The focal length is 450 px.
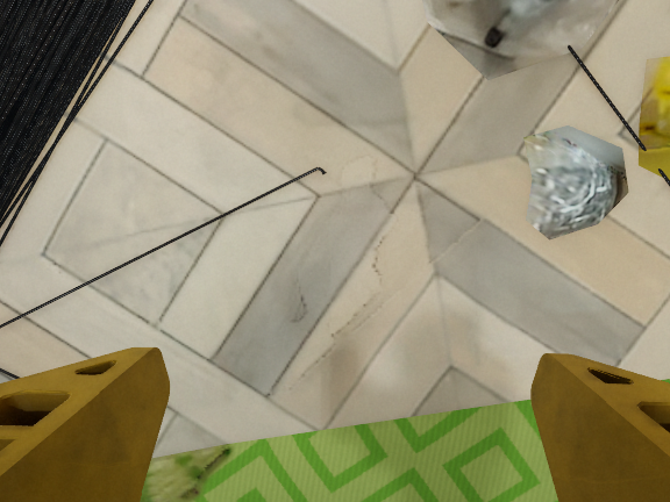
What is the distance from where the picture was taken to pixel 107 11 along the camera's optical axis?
0.343 m

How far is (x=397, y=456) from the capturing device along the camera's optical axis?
382mm

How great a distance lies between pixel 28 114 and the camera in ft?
1.136

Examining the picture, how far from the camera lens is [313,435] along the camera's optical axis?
0.388 meters

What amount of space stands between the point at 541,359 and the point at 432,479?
0.340 meters

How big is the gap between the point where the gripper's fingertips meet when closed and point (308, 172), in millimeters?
277

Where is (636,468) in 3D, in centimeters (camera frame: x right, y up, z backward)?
(4.3, -3.1, -6.5)

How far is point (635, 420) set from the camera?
6.7 centimetres

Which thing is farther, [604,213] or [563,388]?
[604,213]

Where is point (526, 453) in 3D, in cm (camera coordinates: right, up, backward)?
(16.0, -17.0, -37.8)

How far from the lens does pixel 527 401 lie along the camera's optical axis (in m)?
0.379

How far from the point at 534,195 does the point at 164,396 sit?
1.089 feet

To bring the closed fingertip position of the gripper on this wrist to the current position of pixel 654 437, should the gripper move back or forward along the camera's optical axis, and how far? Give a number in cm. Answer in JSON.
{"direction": "back", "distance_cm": 3.5}

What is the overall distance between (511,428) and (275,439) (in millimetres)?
200

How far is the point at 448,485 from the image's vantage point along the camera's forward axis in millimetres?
384

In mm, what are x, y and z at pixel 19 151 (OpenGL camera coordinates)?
(-250, 78, -356)

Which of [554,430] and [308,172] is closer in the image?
[554,430]

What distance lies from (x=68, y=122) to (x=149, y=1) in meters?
0.115

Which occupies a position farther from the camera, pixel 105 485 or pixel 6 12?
pixel 6 12

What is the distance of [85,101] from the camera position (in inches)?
14.15

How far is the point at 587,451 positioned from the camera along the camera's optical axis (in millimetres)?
77

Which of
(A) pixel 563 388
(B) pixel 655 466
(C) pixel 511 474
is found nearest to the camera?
(B) pixel 655 466

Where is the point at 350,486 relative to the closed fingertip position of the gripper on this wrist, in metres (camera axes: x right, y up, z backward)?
(0.011, -0.176, -0.287)

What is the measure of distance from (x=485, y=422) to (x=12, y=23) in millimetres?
480

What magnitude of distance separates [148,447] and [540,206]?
0.339 m

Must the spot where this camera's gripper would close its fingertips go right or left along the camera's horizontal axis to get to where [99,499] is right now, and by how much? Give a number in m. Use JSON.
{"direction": "left", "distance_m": 0.042}

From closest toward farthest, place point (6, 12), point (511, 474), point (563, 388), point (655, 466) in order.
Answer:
point (655, 466)
point (563, 388)
point (6, 12)
point (511, 474)
